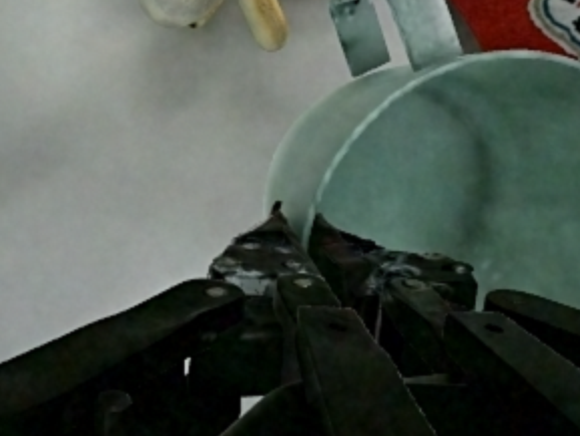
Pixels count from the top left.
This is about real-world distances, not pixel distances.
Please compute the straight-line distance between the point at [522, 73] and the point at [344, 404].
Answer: about 16.9 centimetres
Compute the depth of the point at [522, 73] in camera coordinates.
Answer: about 20.5 centimetres
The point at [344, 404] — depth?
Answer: about 6.8 centimetres
